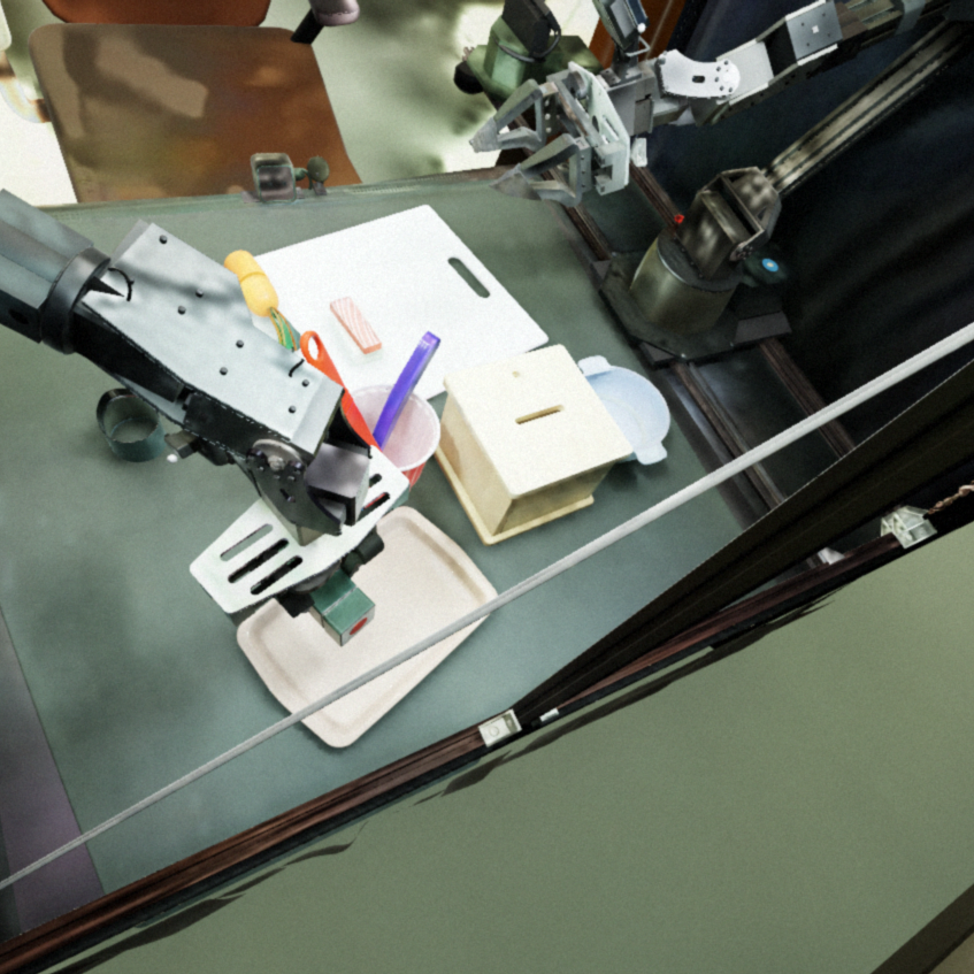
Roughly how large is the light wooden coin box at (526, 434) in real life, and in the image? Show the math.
Physical span ≈ 18.4 cm
Edge pixels: (447, 479), (597, 395)
Apparent span = √((597 − 447)² + (479 − 395)²) = 172 px
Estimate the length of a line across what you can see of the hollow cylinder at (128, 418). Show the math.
Physical span ≈ 8.0 cm
Edge pixels: (113, 388), (149, 461)
Apparent span = √((149 − 113)² + (461 − 388)²) = 81 px
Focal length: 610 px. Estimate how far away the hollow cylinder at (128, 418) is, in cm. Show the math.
Distance = focal length × physical span / apparent span = 610 × 8.0 / 81 = 60.2 cm
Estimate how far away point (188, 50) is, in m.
1.150
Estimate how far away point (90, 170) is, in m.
0.972
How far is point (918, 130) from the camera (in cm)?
73.2
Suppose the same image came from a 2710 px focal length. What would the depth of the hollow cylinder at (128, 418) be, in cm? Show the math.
Distance = focal length × physical span / apparent span = 2710 × 8.0 / 81 = 267.7 cm
